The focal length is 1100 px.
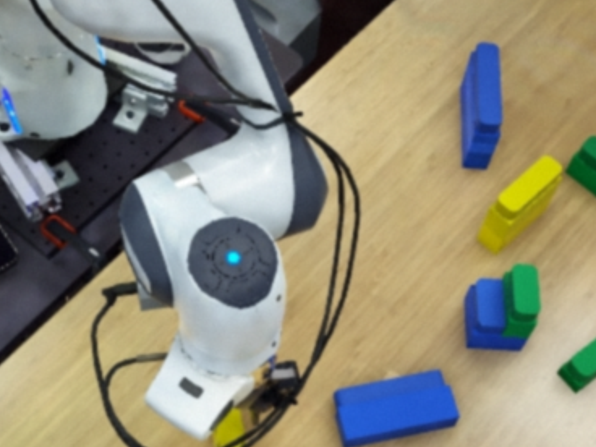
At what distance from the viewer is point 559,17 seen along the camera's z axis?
153.2 centimetres

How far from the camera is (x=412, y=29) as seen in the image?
1505mm

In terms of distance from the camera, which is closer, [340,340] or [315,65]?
[340,340]

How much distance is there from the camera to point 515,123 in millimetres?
1438

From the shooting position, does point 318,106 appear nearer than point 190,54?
Yes

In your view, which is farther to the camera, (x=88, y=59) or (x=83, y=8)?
(x=88, y=59)

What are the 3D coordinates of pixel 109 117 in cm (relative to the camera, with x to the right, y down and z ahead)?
(-24.9, -14.0, 144.7)

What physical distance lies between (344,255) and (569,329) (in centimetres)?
27.6

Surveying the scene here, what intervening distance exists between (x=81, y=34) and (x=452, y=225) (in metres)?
0.500

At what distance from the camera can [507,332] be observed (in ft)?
4.051

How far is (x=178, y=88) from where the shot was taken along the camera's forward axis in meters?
1.480

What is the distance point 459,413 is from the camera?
4.056 ft

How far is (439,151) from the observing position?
140.9 centimetres

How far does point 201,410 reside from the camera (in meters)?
0.927

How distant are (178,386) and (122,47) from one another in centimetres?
69.9

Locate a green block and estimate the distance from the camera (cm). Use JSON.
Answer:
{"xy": [519, 289], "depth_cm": 120.8}

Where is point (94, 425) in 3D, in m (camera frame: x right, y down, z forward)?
(-0.223, 0.221, 1.201)

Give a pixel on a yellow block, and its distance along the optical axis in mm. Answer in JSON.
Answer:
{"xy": [514, 214], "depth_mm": 1265}

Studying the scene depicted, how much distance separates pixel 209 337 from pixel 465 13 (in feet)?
2.683
